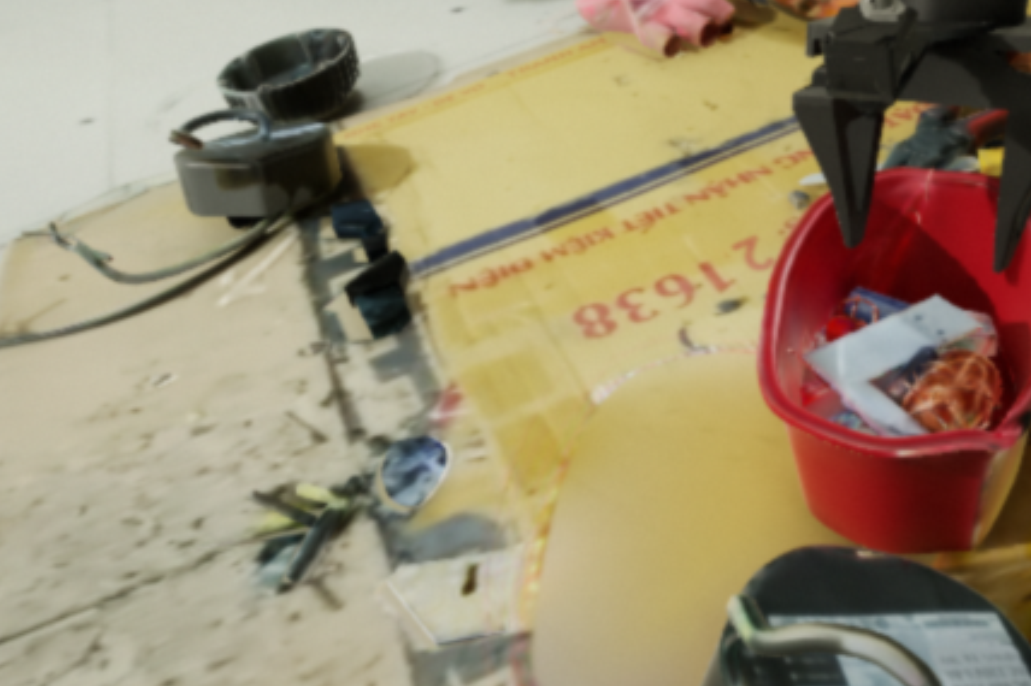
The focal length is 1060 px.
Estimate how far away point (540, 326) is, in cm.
64.1
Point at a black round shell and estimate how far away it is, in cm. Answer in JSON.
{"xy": [311, 85], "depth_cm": 93.0}
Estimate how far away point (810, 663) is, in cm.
35.1
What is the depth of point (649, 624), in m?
0.46
